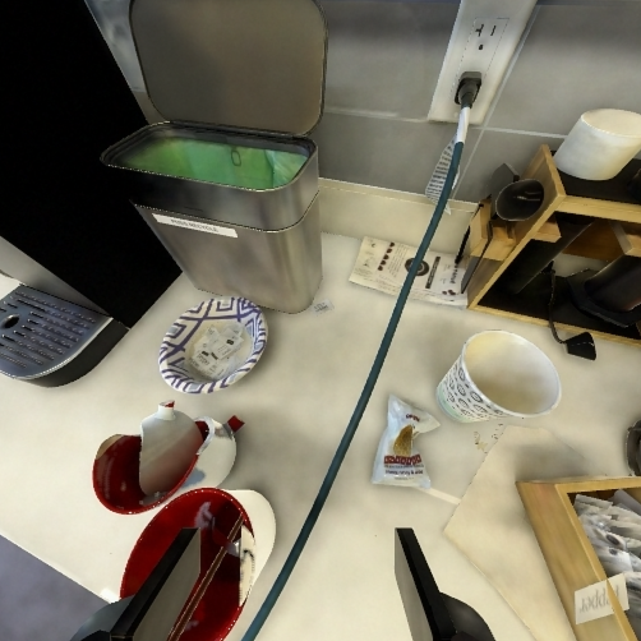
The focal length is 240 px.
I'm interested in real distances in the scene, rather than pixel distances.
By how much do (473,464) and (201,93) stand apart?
0.554m

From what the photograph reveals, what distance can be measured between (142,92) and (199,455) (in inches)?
24.25

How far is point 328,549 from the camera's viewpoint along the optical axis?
253 millimetres

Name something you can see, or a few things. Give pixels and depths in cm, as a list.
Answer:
- white sachet (391, 467): 27.4 cm
- white patterned paper cup (485, 369): 30.1 cm
- wall outlet (490, 37): 25.4 cm
- small white jar (605, 156): 23.4 cm

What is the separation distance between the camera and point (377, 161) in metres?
0.398

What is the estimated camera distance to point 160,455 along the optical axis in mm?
237

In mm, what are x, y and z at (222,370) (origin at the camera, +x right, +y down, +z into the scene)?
(-141, 73, 358)

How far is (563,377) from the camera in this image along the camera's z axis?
1.097 feet

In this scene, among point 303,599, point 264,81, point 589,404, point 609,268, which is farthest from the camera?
point 609,268

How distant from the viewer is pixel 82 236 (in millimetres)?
314

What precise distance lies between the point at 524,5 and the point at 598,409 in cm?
46.7

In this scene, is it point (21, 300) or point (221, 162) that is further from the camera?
point (21, 300)

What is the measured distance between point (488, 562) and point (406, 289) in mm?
286

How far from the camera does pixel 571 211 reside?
0.795 feet

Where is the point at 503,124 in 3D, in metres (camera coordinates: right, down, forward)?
(0.243, -0.258, 0.310)

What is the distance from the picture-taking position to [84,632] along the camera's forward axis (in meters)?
0.074

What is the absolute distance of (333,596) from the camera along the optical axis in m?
0.235

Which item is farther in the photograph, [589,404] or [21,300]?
[21,300]
